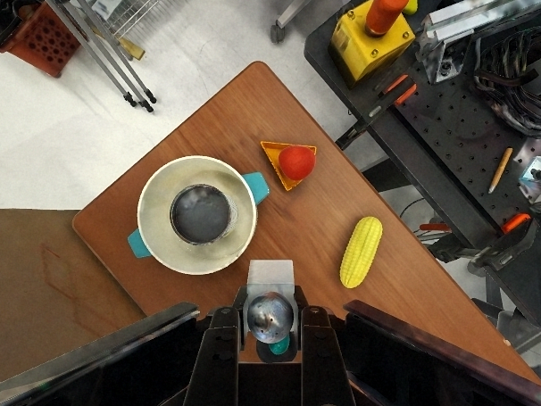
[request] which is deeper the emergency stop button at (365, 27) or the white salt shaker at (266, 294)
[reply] emergency stop button
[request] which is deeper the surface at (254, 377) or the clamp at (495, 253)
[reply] clamp at (495, 253)
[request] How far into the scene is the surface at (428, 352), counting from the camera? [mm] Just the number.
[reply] 62
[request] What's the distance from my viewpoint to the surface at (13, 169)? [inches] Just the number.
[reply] 42.1
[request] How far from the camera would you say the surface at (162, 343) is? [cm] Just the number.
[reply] 7.7
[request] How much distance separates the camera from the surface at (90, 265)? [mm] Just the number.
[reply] 273
